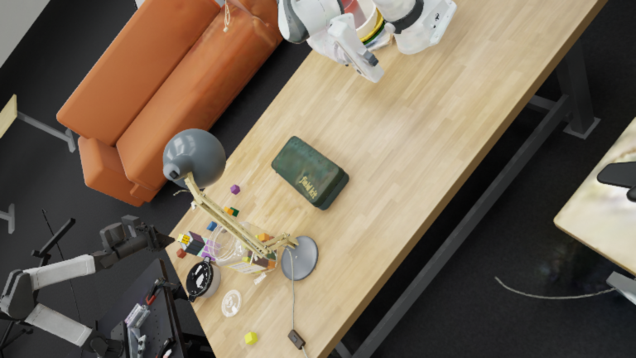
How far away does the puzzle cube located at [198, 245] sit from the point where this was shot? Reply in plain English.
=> From where the picture was taken, the puzzle cube located at [198, 245] is about 1.42 m away.
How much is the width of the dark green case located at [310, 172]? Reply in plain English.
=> The dark green case located at [310, 172] has a width of 0.14 m.
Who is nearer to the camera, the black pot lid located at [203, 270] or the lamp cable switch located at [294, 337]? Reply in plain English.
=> Of the black pot lid located at [203, 270] and the lamp cable switch located at [294, 337], the shallower in depth is the lamp cable switch.
